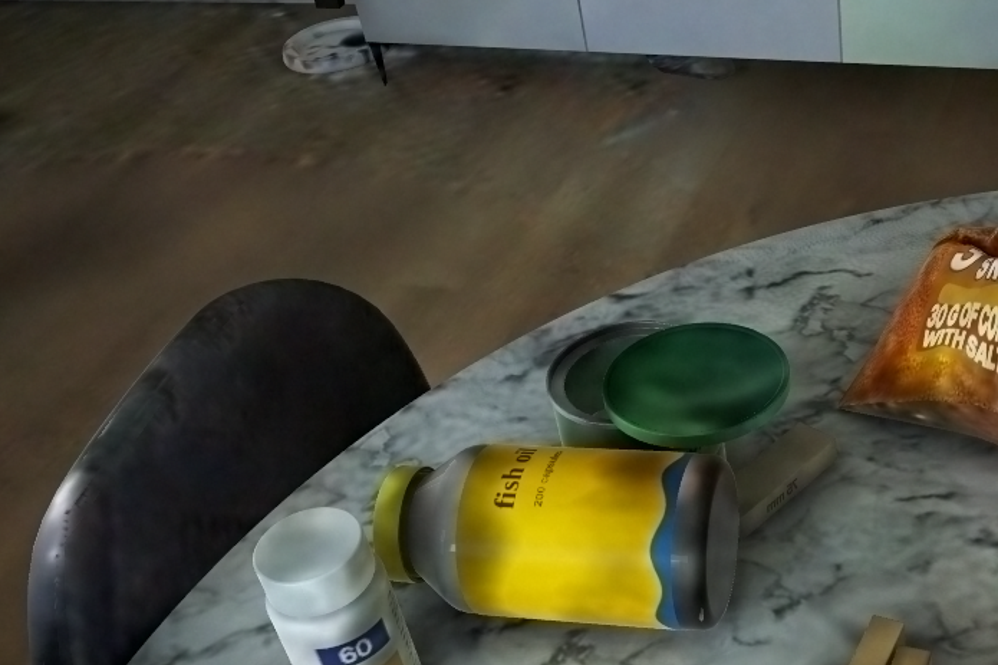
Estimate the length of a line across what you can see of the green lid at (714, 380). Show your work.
Actual span ≈ 9.1 cm
Opposite edges: (604, 403), (789, 366)
Span in pixels = √((789 − 604)² + (403 − 366)²) = 189 px
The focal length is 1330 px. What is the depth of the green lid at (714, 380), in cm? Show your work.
Distance from the camera = focal length × actual span / span in pixels = 1330 × 9.1 / 189 = 64.0 cm
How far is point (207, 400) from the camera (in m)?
0.742
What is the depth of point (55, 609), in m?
0.618
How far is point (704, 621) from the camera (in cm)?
58.0
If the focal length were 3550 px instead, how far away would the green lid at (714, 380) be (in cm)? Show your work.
Distance from the camera = focal length × actual span / span in pixels = 3550 × 9.1 / 189 = 170.9 cm
